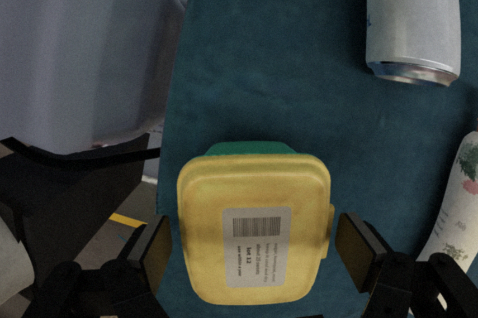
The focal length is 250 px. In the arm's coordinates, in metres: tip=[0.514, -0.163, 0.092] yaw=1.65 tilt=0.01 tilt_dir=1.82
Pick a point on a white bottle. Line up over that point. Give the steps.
White bottle: at (476, 170)
Where the gripper would land: (250, 185)
Error right in the image ≈ 0.180 m
Error up in the image ≈ 0.017 m
Image right, in the arm's axes = (cos(yaw), sin(yaw)) = (cos(1.65), sin(1.65)) = (-0.079, 0.997)
Image up, in the arm's axes = (-sin(yaw), cos(yaw)) = (-0.997, -0.079)
Move = error right · image right + error up · image up = 0.180 · (-0.079, 0.997) + 0.017 · (-0.997, -0.079) = (-0.031, 0.178) m
Target = tip + move = (0.514, -0.163) + (-0.031, 0.178) = (0.483, 0.015) m
Distance to move = √((-0.031)² + 0.178²) = 0.181 m
Lined up already (within 0.02 m)? 0.181 ≥ 0.02, so no
